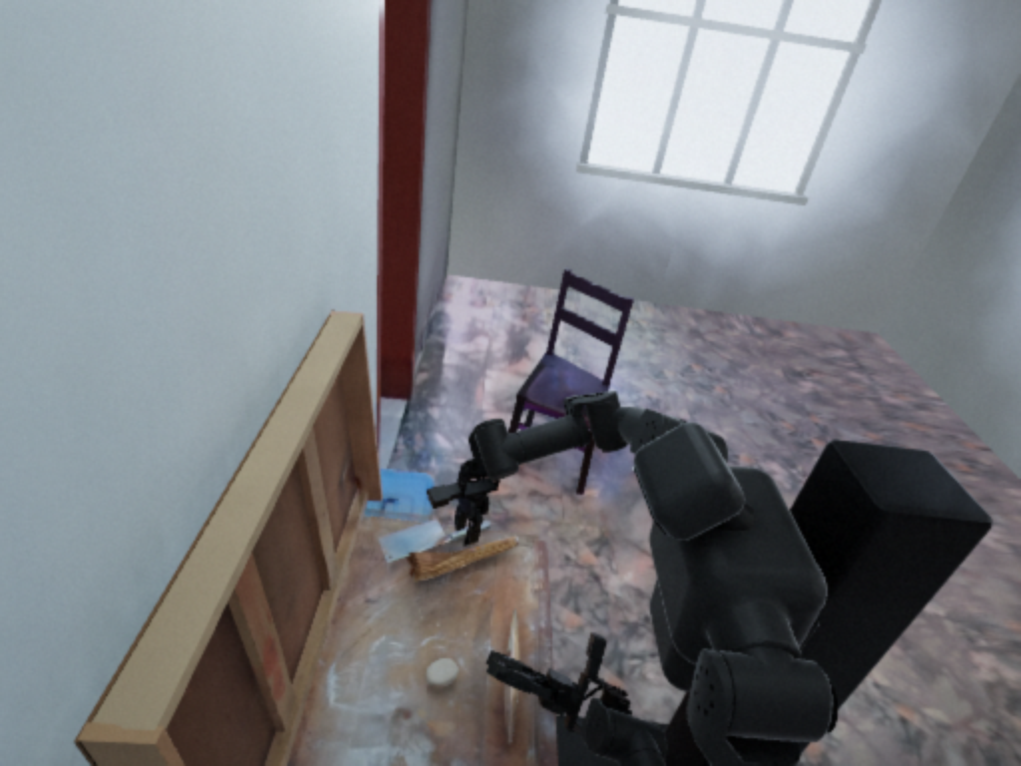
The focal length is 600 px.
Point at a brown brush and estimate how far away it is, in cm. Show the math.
Pixel: (429, 567)
Edge pixels: (410, 567), (500, 553)
Size in pixels = sqrt((500 - 410)**2 + (567 - 553)**2) = 91 px
True size ~ 23.9 cm
Distance from the camera = focal length * true size / size in pixels = 600 * 23.9 / 91 = 157.6 cm
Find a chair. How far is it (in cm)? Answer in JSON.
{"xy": [555, 372], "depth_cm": 277.0}
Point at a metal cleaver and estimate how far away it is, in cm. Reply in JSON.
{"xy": [415, 541], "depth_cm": 160.9}
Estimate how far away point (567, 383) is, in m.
2.70
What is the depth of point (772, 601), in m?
0.75
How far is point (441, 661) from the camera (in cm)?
130.9
